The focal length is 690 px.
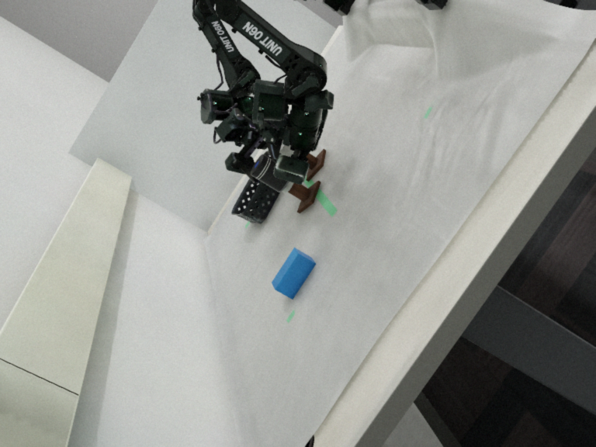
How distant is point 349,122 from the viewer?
1.557 m

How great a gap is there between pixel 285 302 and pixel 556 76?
0.645m

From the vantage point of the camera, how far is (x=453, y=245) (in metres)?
0.895

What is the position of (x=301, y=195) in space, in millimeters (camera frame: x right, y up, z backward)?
(8, 61, -1495)

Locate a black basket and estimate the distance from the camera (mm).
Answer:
[265, 202], 1739 mm

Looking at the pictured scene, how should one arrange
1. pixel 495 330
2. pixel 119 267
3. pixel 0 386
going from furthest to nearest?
pixel 119 267 > pixel 495 330 > pixel 0 386

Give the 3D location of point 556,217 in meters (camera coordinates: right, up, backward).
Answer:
(0.744, 0.017, -1.995)

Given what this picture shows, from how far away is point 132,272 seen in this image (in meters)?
1.545

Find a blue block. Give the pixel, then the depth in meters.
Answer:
(292,272), 1.271 meters

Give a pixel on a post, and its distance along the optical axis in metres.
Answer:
(303,192), 1.495 metres

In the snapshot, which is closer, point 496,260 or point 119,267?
point 496,260

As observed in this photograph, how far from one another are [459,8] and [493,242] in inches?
18.16

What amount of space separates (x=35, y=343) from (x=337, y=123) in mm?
920

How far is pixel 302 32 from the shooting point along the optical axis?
7.253 ft

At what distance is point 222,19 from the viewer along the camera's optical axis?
1173 millimetres

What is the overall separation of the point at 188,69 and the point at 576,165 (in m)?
1.585

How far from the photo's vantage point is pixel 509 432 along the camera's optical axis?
171.4 cm

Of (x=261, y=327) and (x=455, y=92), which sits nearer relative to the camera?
(x=455, y=92)

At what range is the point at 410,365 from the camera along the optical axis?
2.742ft

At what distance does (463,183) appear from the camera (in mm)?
949
